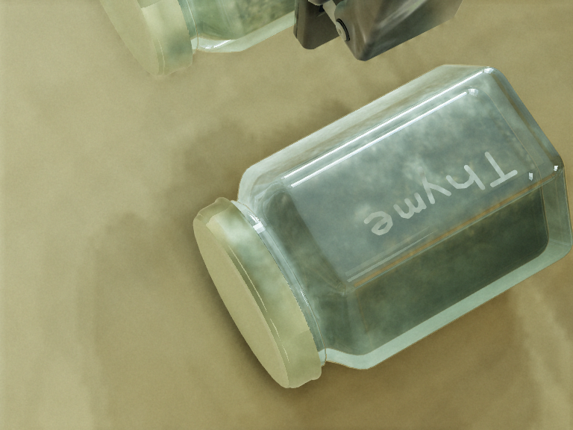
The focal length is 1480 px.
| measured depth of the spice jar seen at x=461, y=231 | 38 cm |
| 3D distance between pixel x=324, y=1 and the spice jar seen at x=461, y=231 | 7 cm |
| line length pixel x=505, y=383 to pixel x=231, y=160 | 11 cm |
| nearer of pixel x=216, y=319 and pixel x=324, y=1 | pixel x=324, y=1 |
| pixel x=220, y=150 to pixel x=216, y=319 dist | 5 cm |
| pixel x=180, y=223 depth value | 44 cm |
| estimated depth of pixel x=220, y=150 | 45 cm |
